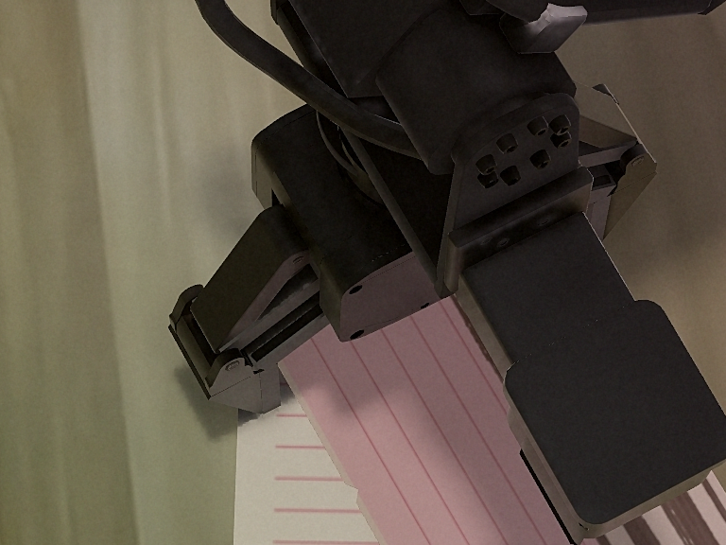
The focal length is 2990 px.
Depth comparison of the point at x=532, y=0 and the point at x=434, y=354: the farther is the point at x=434, y=354.
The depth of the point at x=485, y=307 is 75.8 cm.
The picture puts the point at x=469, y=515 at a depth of 89.0 cm.
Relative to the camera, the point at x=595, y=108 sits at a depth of 85.7 cm.
